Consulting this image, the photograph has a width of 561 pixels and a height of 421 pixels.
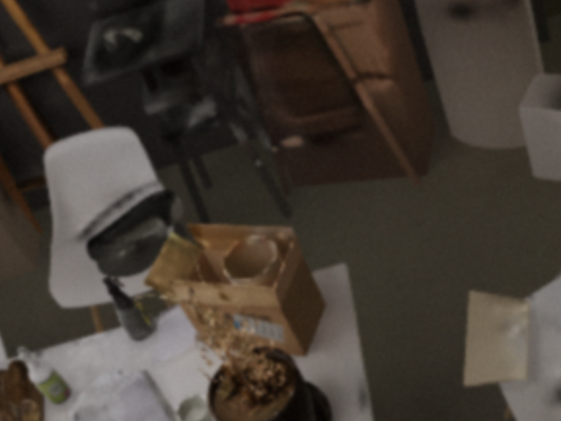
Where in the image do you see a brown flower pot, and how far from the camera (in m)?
(258, 420), 2.221 m

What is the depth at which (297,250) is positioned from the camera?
96.81 inches

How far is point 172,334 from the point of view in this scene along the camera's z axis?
274.5cm

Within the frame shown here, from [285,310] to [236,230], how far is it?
0.250 m

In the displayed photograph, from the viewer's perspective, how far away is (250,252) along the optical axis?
2.514m

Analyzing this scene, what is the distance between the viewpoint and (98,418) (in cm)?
260.6

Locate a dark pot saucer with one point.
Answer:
(318, 402)

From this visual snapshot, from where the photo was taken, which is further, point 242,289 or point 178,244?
point 178,244

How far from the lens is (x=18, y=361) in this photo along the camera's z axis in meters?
2.758

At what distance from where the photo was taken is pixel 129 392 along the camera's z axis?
2.623m

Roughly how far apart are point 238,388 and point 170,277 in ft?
1.382

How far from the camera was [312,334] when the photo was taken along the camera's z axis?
2.564 m

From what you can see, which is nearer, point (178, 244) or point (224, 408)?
point (224, 408)

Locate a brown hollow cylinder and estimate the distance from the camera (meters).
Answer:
(261,264), 2.545 meters

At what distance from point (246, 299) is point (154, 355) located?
0.426 meters

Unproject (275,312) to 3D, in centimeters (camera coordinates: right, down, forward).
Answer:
(-1.2, 25.0, 242.1)

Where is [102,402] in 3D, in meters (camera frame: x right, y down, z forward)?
(-0.470, 0.507, 2.636)

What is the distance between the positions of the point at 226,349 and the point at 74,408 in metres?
0.620

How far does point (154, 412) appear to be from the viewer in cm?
255.3

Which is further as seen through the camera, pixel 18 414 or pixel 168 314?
pixel 168 314
